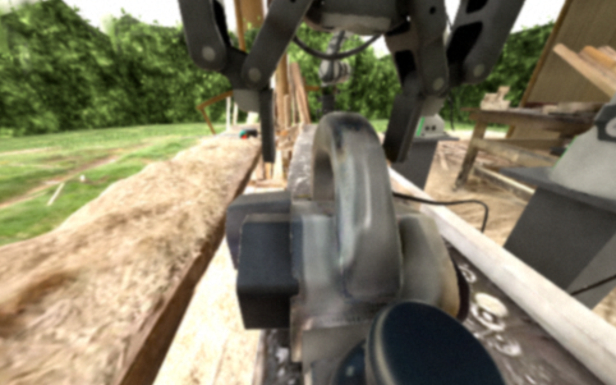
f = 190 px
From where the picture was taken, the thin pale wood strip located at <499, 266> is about 19.3 cm away.
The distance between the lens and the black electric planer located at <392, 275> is 10.5 cm.
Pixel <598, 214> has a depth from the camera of 36.6 cm.
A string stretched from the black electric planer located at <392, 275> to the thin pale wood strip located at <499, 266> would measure 16.8 cm.
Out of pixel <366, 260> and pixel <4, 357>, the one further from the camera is pixel <4, 357>.
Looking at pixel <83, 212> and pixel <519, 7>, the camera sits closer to pixel <519, 7>.
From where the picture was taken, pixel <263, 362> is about 13.6 cm away.
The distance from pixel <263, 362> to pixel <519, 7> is 23.9 cm.
